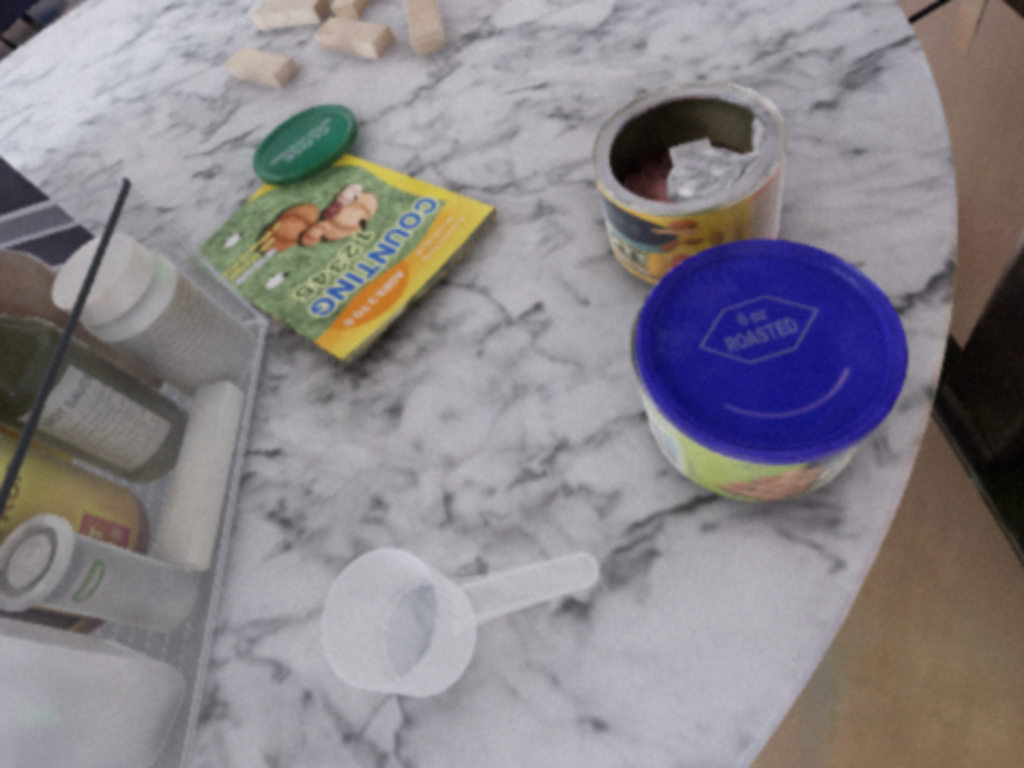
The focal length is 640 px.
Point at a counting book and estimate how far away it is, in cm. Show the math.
Location: (370, 228)
Endpoints: (268, 313), (406, 176)
Apparent size = √((406 − 268)² + (313 − 176)²) = 194 px
Physical size ≈ 12.7 cm
Distance = focal length × physical size ÷ apparent size = 640 × 12.7 ÷ 194 = 41.9 cm
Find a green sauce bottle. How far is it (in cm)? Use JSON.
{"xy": [18, 346], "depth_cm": 27.8}
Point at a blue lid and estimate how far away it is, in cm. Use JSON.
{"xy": [788, 355], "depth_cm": 22.2}
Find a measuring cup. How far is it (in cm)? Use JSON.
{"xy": [419, 653], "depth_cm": 26.6}
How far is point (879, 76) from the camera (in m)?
0.357
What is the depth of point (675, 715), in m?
0.228
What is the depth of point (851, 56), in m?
0.372
